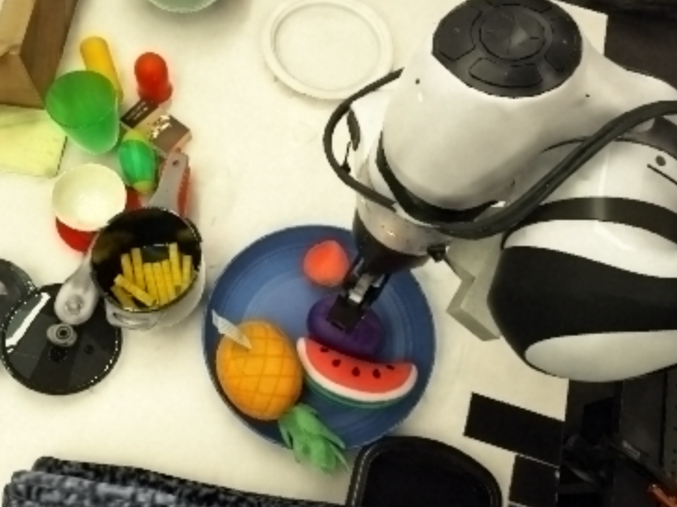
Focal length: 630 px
d(the white plate at pixel (x=304, y=56), the plush watermelon slice at pixel (x=321, y=375)) (mm): 443
the black pot at pixel (x=122, y=235) distance from the plush pineapple at pixel (x=258, y=358) (mm): 213
the white plate at pixel (x=304, y=56) depth from viewpoint (mm): 847
the plush watermelon slice at pixel (x=321, y=375) depth (from camera) (mm): 631
